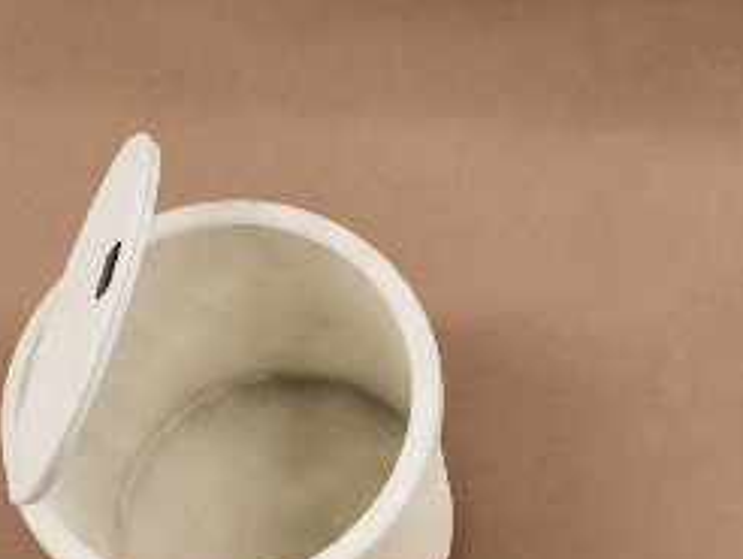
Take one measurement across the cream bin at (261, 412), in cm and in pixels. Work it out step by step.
True size ≈ 16.7 cm
Opposite edges: (24, 331), (449, 544)
Size in the image = √((449 − 24)² + (544 − 331)²) = 475 px
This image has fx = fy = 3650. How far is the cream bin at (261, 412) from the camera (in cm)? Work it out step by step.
Depth = focal length × true size ÷ size in the image = 3650 × 16.7 ÷ 475 = 128.3 cm
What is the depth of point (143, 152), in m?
1.122
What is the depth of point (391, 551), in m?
1.201
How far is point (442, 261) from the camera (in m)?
1.351
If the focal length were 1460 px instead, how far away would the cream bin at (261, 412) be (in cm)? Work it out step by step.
Depth = focal length × true size ÷ size in the image = 1460 × 16.7 ÷ 475 = 51.3 cm
